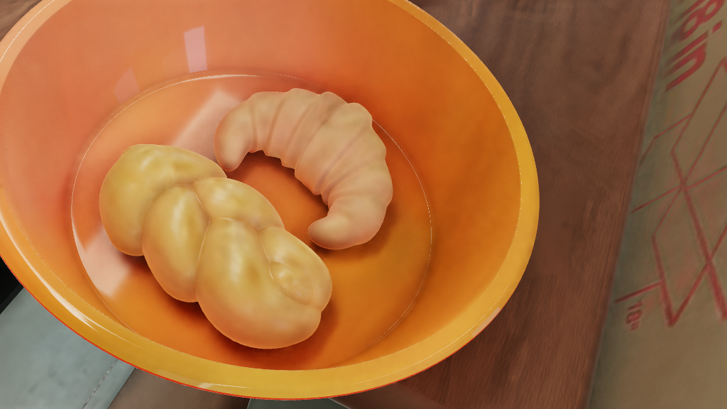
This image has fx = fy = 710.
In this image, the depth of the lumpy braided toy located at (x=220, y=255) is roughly 193 millimetres.
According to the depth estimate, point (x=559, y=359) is 234 millimetres from the camera.
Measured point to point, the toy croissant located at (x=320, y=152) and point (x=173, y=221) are 55 millimetres apart.
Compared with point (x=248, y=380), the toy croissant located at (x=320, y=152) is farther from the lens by 71 millimetres.
